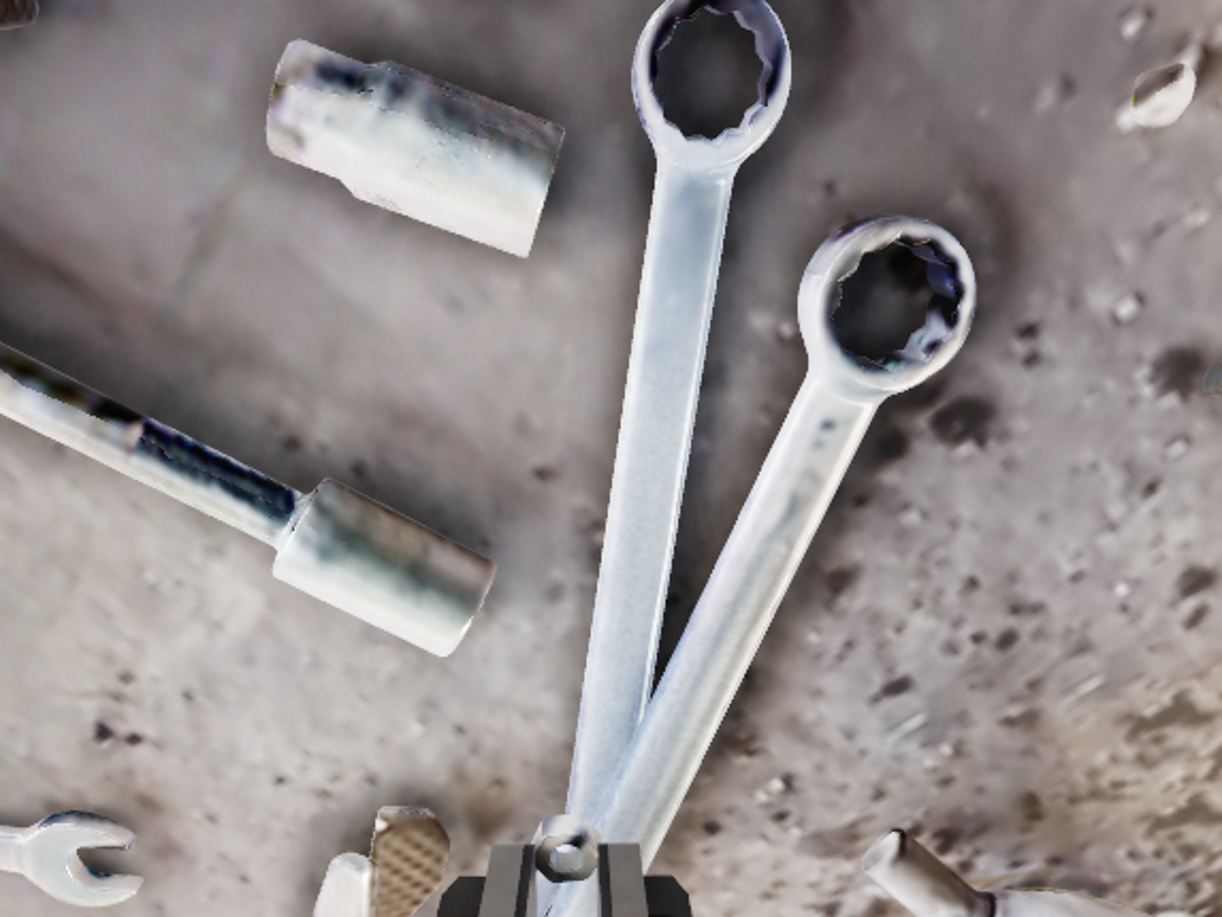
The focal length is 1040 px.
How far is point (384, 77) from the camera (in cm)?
15.2
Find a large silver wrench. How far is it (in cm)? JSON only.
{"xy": [638, 587], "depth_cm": 20.4}
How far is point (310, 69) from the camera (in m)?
0.151
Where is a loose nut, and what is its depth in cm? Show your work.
Location: (549, 862)
Opposite edges: (566, 815), (566, 882)
Apparent span = 882 − 815 = 67 px
Physical span ≈ 1.1 cm
Distance from the camera = focal length × physical span / apparent span = 1040 × 1.1 / 67 = 17.1 cm
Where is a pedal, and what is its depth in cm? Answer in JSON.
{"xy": [340, 911], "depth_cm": 24.2}
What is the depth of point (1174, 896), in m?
0.254
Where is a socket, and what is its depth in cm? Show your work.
Location: (453, 171)
Opposite edges: (271, 92), (547, 191)
Apparent span = √((547 − 271)² + (191 − 92)²) = 293 px
Physical span ≈ 4.2 cm
Distance from the camera = focal length × physical span / apparent span = 1040 × 4.2 / 293 = 14.9 cm
